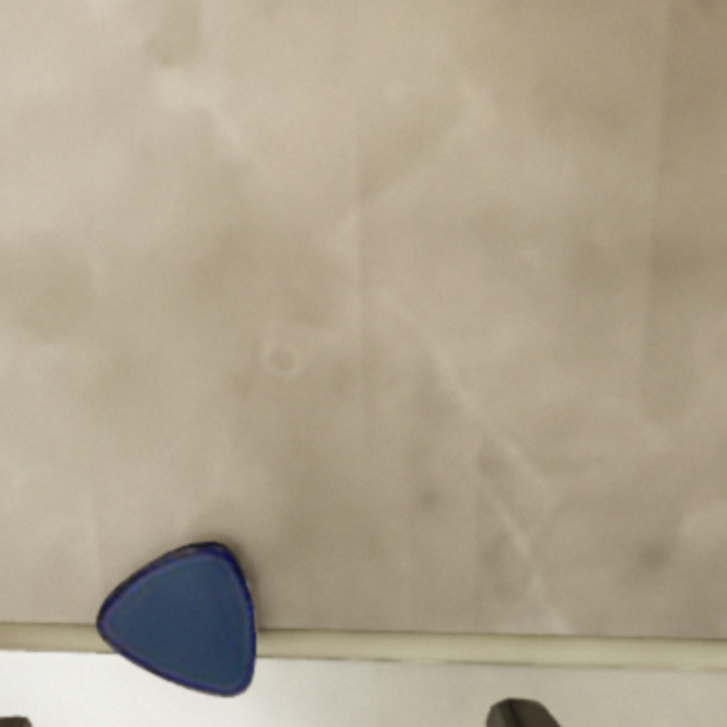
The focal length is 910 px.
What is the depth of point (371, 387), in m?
0.144
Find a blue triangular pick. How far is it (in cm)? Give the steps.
Position in the image: (168, 603)
Edge pixels: (96, 619), (256, 619)
Size in the image = 256 - 96 = 160 px
Real size ≈ 2.9 cm
Distance = focal length × real size / size in the image = 910 × 2.9 / 160 = 16.5 cm
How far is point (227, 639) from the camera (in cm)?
15.8
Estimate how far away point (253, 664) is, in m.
0.160
